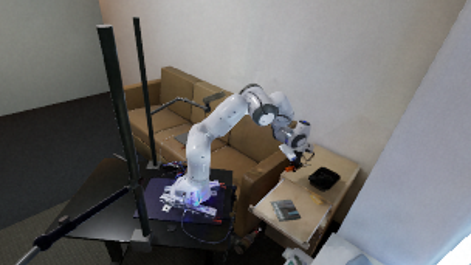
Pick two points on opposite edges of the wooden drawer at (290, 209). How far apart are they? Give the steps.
Actual size ≈ 34.1 cm
Endpoints: (266, 195), (317, 226)
Size in pixels = sqrt((317 - 266)^2 + (226 - 195)^2) = 60 px
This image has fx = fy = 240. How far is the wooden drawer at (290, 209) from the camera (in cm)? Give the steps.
Depth = focal length * actual size / size in pixels = 240 * 34.1 / 60 = 136.4 cm
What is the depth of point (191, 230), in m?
1.223
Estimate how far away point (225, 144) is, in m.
2.464
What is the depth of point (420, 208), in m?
0.922
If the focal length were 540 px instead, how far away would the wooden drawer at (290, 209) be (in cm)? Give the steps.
Depth = focal length * actual size / size in pixels = 540 * 34.1 / 60 = 306.9 cm
